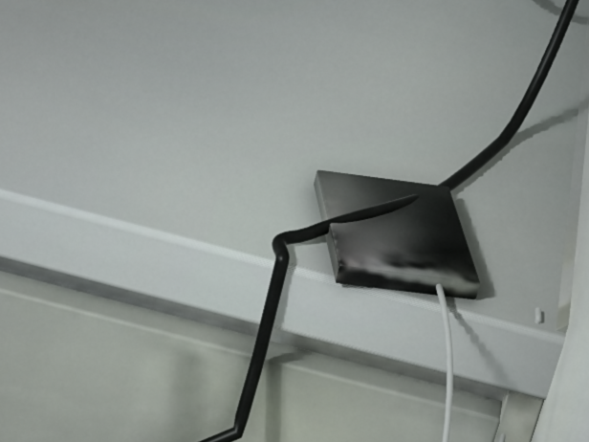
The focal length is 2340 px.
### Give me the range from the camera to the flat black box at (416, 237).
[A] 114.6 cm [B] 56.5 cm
A

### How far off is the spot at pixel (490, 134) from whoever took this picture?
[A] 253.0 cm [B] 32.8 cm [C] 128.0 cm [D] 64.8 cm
C

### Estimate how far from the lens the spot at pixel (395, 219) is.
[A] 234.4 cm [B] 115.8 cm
B

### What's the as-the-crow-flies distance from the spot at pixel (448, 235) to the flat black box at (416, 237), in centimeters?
1.8 cm

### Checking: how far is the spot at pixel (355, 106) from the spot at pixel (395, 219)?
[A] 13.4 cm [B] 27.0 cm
A

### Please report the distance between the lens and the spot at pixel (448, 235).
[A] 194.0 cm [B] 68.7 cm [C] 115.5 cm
C

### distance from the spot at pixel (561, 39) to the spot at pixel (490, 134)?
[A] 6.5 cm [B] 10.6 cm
A

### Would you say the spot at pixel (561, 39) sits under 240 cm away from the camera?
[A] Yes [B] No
A

